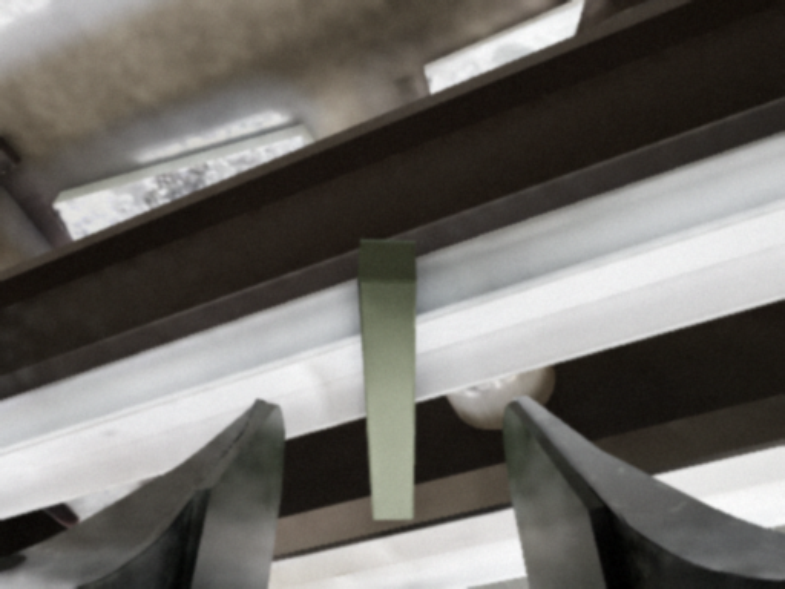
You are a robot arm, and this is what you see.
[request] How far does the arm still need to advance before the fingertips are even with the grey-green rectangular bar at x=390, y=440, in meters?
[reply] About 0.006 m along the axis.
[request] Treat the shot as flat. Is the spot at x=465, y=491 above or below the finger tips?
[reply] In the shot, the spot at x=465, y=491 is below the finger tips.
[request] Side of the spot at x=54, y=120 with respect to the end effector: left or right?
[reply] Easy: left.
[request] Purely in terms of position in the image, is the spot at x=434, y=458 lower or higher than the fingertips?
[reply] The spot at x=434, y=458 is lower in the image.
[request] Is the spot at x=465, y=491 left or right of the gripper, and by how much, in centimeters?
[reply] Around 2.6 cm right.
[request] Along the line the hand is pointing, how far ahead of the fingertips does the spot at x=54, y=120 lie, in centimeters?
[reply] Around 22.5 cm forward.
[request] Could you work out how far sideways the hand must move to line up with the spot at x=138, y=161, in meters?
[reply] 0.130 m left or so.
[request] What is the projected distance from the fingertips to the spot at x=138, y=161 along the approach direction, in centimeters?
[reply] 22.0 cm from the fingertips.
